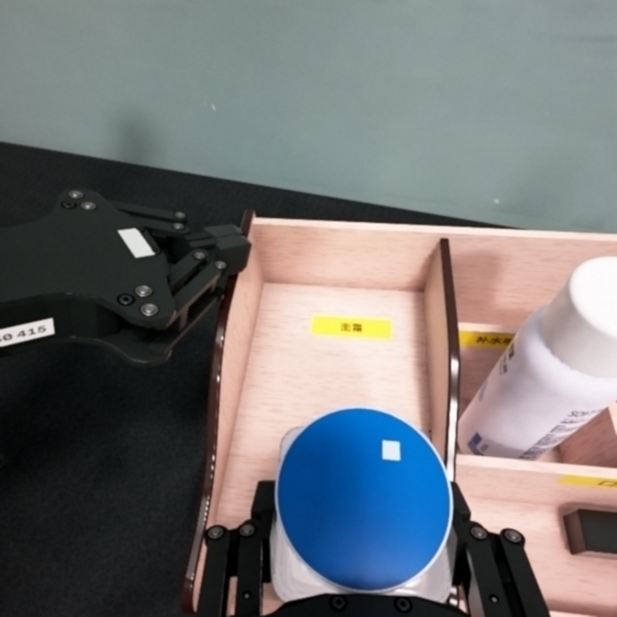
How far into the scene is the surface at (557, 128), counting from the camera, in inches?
14.1 in.
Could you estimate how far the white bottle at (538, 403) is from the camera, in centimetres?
17.7 cm.
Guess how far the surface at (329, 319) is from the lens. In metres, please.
0.271 m.
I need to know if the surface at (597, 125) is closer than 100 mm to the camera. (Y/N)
N.
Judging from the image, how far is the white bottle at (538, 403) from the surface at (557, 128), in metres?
0.282 m.
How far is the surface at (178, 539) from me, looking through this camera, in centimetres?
28.2 cm.
